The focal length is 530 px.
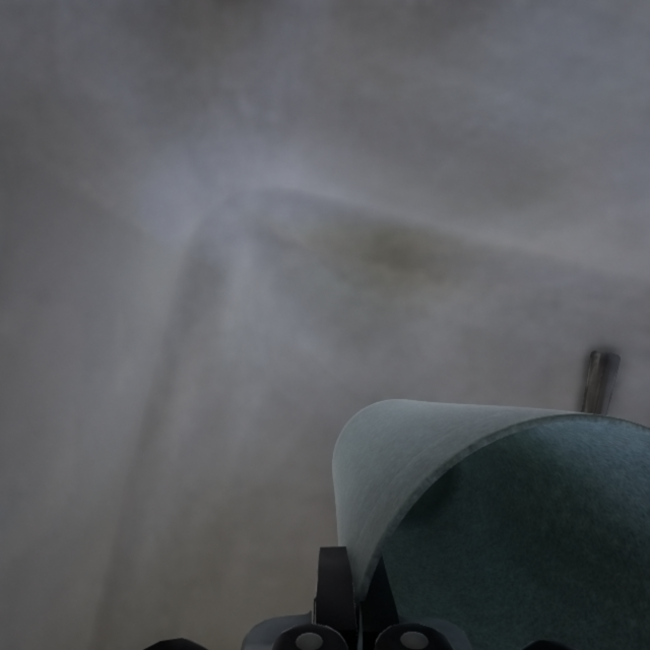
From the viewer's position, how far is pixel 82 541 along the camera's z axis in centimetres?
20.5

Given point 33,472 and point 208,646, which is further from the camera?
point 208,646

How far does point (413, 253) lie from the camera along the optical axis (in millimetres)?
296

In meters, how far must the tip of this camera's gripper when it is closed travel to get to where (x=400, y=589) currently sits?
0.068

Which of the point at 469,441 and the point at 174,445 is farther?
the point at 174,445

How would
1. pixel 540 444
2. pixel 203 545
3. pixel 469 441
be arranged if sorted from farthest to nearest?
pixel 203 545
pixel 540 444
pixel 469 441

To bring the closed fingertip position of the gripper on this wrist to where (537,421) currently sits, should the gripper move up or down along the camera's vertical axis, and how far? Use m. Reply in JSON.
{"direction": "up", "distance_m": 0.043}

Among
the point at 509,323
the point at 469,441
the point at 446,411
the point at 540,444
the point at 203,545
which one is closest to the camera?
the point at 469,441

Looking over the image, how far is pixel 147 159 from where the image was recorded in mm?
169

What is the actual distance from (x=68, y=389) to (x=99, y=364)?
0.064 feet

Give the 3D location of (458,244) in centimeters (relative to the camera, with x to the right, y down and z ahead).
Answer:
(7.2, -4.4, 28.6)

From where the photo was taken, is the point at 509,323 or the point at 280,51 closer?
the point at 280,51

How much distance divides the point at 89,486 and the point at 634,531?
0.181m

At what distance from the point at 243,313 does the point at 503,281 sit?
150mm

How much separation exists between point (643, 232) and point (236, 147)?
0.171 m

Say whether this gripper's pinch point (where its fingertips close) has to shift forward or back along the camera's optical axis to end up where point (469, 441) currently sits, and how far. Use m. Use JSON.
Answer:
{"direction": "back", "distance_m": 0.022}

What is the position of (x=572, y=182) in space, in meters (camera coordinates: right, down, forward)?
(0.089, -0.052, 0.191)

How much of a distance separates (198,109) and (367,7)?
0.065 m

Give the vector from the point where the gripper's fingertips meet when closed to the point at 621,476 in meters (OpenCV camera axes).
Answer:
(0.071, -0.022, 0.013)

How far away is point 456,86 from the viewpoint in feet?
0.489

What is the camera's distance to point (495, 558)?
0.187 metres

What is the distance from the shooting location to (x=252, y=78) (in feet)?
0.526

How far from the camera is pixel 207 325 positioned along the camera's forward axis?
27.9 centimetres

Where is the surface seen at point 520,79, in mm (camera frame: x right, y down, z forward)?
(52, -65, 139)

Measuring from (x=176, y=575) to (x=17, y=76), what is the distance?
26.4 cm

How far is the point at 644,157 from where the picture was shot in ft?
0.537

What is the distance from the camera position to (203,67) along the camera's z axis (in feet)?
0.483
